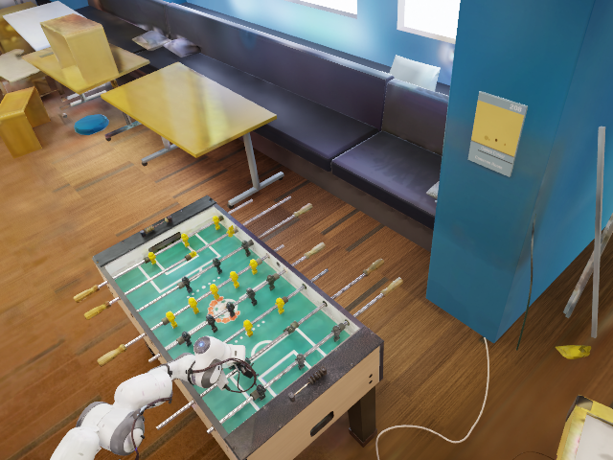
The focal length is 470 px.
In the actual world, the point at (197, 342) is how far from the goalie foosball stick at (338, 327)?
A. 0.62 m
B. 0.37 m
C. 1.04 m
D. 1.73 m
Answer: A
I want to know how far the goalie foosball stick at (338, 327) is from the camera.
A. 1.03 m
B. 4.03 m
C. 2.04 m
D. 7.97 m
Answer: C
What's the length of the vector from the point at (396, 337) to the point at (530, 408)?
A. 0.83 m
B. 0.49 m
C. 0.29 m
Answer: A
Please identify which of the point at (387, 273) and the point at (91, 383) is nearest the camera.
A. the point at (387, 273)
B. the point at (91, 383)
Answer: B
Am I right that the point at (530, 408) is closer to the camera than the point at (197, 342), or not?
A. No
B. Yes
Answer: A
